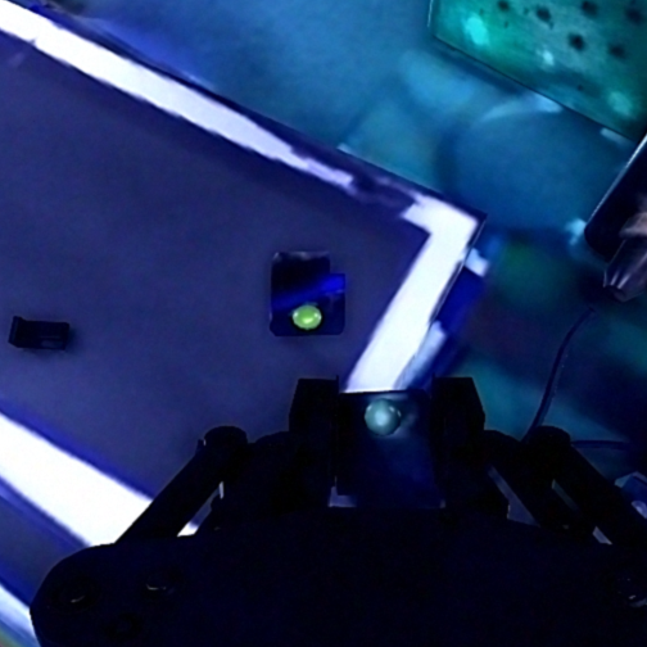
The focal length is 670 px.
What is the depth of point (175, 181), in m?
0.245
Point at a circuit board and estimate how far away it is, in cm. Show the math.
Location: (307, 285)
Endpoints: (307, 251), (307, 335)
Size in pixels = 335 - 251 = 84 px
Real size ≈ 3.0 cm
Distance from the camera = focal length × real size / size in pixels = 670 × 3.0 / 84 = 23.9 cm
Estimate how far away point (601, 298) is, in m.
0.245
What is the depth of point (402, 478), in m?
0.155
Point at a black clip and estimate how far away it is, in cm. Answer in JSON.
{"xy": [45, 336], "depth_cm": 22.2}
